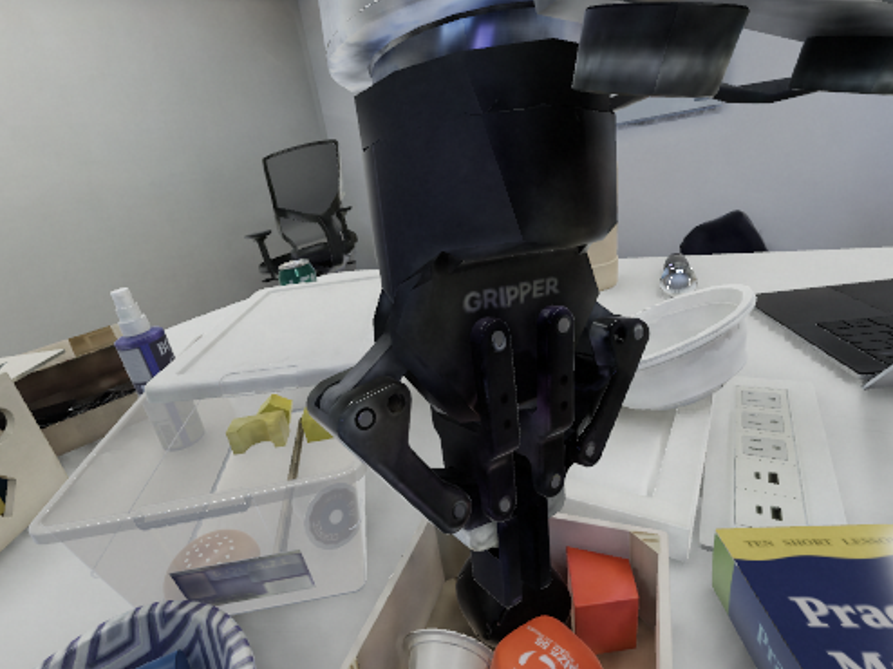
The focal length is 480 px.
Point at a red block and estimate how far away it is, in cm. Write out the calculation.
Location: (601, 588)
Endpoints: (571, 601), (637, 596)
Apparent span = √((637 − 571)² + (601 − 596)²) = 66 px
Actual span ≈ 3.3 cm
Depth = focal length × actual span ÷ apparent span = 480 × 3.3 ÷ 66 = 24.0 cm
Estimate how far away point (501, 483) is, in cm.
15.5
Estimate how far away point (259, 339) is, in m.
0.470
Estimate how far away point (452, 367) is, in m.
0.140
